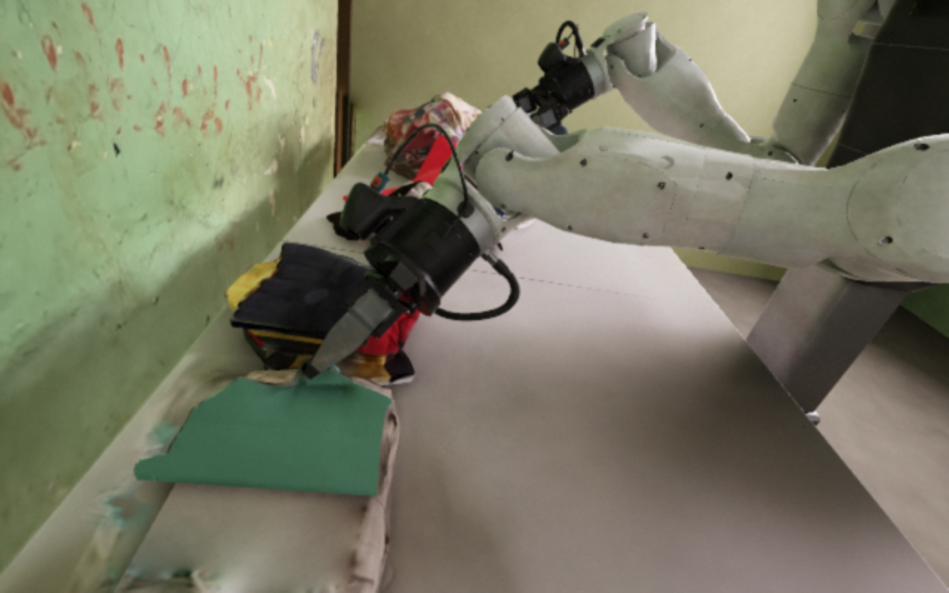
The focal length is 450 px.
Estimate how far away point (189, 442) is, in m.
0.333
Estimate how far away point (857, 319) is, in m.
0.608
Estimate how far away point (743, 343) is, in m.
0.683
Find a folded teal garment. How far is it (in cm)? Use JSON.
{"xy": [306, 438], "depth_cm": 34.5}
